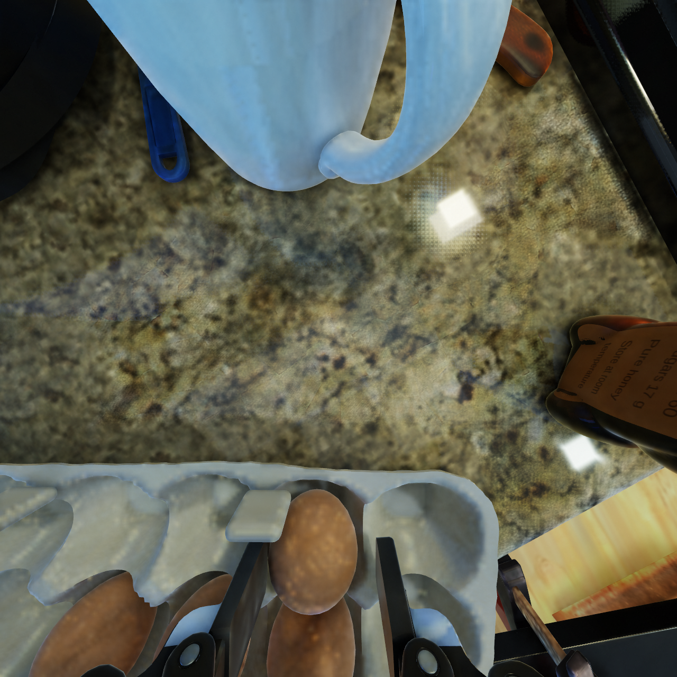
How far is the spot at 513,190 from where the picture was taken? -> 13.7 cm
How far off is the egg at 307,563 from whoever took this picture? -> 9.1 cm
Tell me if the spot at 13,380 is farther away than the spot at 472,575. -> yes
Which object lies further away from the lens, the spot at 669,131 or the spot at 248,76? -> the spot at 669,131
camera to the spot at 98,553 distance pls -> 12.3 cm
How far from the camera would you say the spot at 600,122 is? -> 13.6 cm
